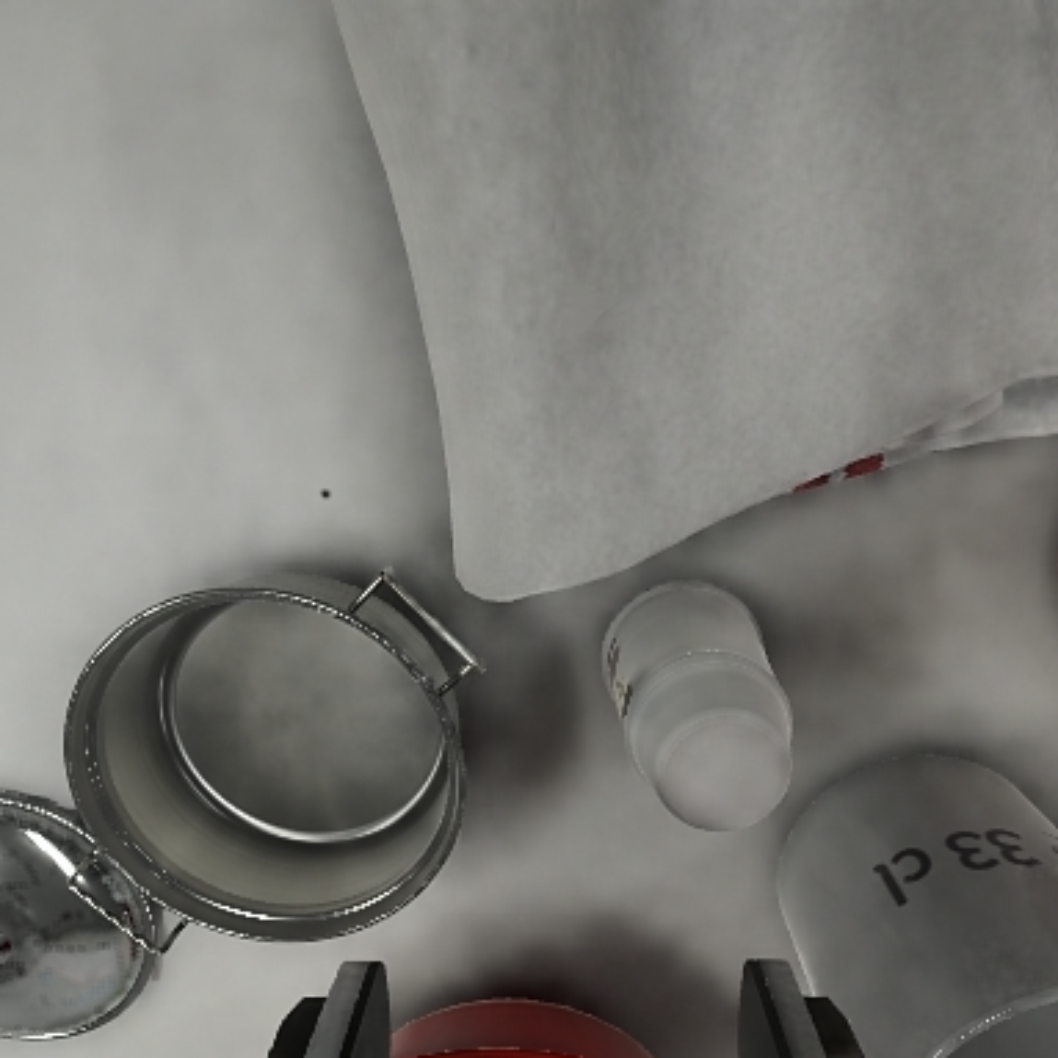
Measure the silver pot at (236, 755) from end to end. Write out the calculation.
True size ≈ 9.9 cm
Endpoints: (66, 774), (461, 749)
Size in the image = √((461 − 66)² + (774 − 749)²) = 396 px
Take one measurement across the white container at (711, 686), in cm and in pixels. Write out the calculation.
True size ≈ 3.6 cm
Endpoints: (624, 736), (774, 677)
Size in the image = √((774 − 624)² + (736 − 677)²) = 161 px
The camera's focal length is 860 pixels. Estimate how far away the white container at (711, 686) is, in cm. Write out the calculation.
Depth = focal length × true size / size in the image = 860 × 3.6 / 161 = 19.2 cm
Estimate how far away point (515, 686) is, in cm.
24.9
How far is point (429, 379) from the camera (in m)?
0.22
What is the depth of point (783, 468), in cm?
20.5
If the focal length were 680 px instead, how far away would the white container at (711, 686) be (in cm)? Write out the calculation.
Depth = focal length × true size / size in the image = 680 × 3.6 / 161 = 15.2 cm
